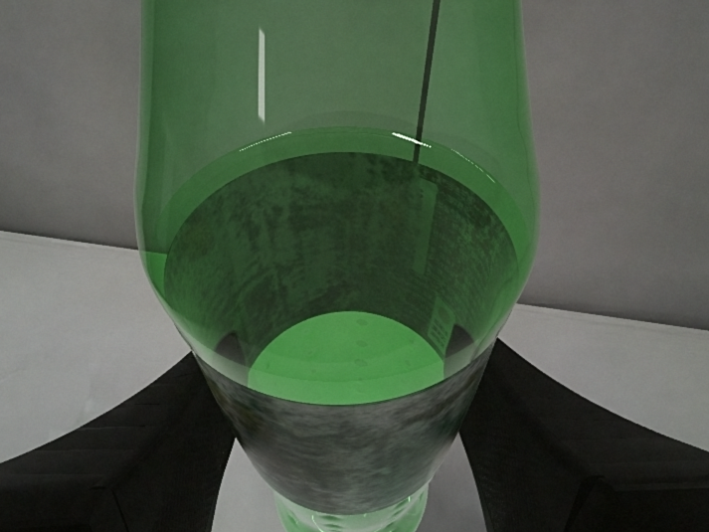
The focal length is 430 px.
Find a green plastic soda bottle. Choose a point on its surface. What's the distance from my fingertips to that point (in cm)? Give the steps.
Where the fingertips would meet: pixel (346, 345), depth ~ 12.4 cm
Green plastic soda bottle: pixel (387, 169), depth ~ 3.9 cm
Forward = object depth - fingertip depth = 3.9 - 12.4 = -8.5 cm
Right of the fingertips ~ 0.7 cm
Down from the fingertips ~ -2.8 cm
Distance = sqrt(forward**2 + right**2 + down**2) = sqrt((-8.5)**2 + 0.7**2 + (-2.8)**2) = 9.0 cm
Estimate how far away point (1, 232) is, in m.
0.347
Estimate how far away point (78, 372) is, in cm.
25.8
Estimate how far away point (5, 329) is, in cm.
28.0
